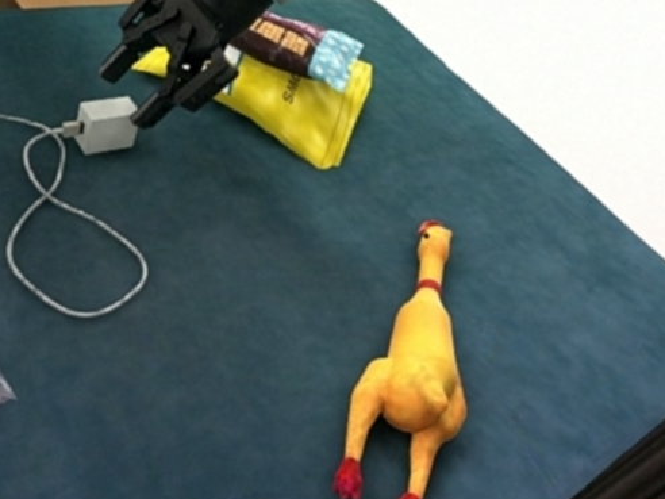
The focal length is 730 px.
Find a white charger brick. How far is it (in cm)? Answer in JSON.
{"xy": [110, 127], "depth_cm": 67.8}
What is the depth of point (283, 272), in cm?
65.9
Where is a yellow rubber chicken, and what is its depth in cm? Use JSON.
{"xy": [418, 403], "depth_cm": 54.4}
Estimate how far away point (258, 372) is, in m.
0.572
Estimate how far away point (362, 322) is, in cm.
64.6
